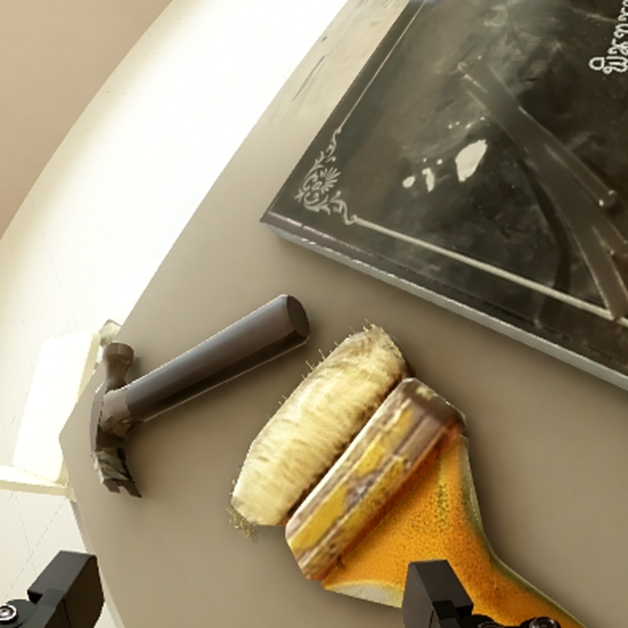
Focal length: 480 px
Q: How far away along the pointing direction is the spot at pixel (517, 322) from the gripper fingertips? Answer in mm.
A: 83 mm.
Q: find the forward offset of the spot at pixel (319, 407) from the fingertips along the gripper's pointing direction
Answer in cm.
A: 12.3 cm.
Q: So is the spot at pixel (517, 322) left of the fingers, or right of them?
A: Right.
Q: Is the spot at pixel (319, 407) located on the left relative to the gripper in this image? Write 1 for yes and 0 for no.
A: 0
